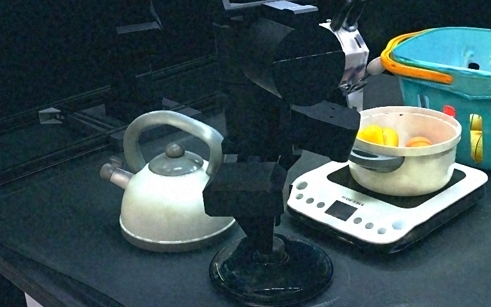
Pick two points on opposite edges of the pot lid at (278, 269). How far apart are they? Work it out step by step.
True size ≈ 11.4 cm
Edges: (209, 276), (332, 264)
Apparent size = √((332 - 209)² + (276 - 264)²) = 124 px
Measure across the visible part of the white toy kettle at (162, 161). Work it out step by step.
True size ≈ 14.2 cm
Edges: (154, 111), (177, 252)
Apparent size = √((177 - 154)² + (252 - 111)²) = 143 px
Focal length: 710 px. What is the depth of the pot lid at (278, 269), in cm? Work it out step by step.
Distance = focal length · true size / apparent size = 710 · 11.4 / 124 = 65.3 cm
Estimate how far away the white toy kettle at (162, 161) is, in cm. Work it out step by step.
Distance = focal length · true size / apparent size = 710 · 14.2 / 143 = 70.5 cm
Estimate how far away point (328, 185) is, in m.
0.745
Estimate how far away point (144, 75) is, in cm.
97.3
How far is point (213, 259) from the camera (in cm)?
67.0
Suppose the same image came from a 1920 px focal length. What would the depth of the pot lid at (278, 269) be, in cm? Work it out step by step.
Distance = focal length · true size / apparent size = 1920 · 11.4 / 124 = 176.5 cm
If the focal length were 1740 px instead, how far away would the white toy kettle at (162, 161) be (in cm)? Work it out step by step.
Distance = focal length · true size / apparent size = 1740 · 14.2 / 143 = 172.8 cm
